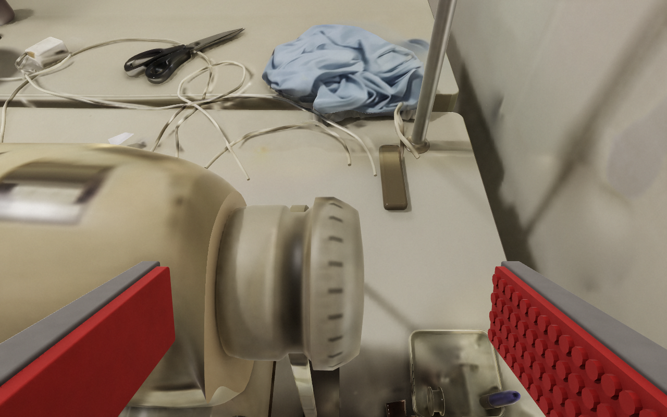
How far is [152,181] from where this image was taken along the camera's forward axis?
152 mm

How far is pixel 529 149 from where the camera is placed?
633 mm

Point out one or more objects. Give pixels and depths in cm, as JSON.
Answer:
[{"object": "black-handled scissors", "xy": [161, 56], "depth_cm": 61.7}, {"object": "grey thread stand pole", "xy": [439, 39], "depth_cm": 38.4}, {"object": "white charger plug", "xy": [44, 54], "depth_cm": 60.4}, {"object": "sewing machine handwheel", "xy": [319, 276], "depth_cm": 15.7}, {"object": "bobbin", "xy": [433, 400], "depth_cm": 29.8}]

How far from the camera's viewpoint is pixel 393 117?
0.536 meters

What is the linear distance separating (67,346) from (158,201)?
8.8 cm

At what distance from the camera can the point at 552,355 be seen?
75 millimetres

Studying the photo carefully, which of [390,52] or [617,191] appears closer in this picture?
[617,191]

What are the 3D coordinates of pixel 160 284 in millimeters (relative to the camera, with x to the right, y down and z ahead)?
(-43, 19, 98)

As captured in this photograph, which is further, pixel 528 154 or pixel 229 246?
pixel 528 154

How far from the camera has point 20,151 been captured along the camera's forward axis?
0.566ft

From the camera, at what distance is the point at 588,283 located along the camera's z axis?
48.3cm

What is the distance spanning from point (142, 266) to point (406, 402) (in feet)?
0.915

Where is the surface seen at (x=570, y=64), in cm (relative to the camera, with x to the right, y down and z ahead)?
(31.3, -19.1, 52.3)

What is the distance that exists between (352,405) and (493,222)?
0.240m

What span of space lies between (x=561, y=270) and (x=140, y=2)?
0.859m

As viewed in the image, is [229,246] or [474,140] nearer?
[229,246]

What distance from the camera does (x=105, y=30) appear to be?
2.261ft

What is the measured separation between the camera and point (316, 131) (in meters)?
0.519
